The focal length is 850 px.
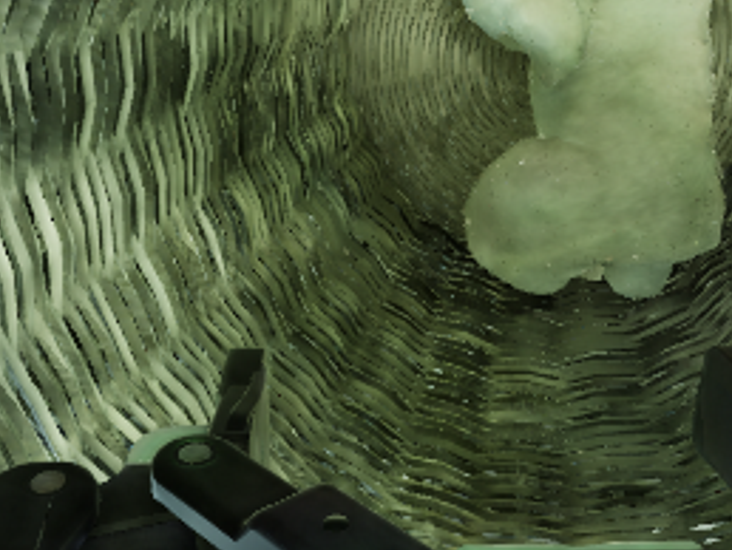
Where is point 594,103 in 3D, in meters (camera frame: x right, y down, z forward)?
(0.081, -0.060, 0.314)

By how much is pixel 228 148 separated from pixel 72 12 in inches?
3.98

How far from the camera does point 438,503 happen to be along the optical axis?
279mm

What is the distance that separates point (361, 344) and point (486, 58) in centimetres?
14.5

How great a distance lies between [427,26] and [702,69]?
12.3 centimetres

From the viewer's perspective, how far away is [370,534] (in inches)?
3.54

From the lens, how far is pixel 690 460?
283 mm

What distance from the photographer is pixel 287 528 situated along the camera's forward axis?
0.298 feet

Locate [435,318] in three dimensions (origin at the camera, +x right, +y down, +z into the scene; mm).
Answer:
(29, 20, 365)

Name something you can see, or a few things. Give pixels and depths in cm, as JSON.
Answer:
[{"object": "white teddy bear", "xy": [651, 77], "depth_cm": 31.4}]

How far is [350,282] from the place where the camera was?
0.347 meters

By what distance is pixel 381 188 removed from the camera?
16.07 inches

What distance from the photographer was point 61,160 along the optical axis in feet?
0.701

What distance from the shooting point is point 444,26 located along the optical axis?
0.388m
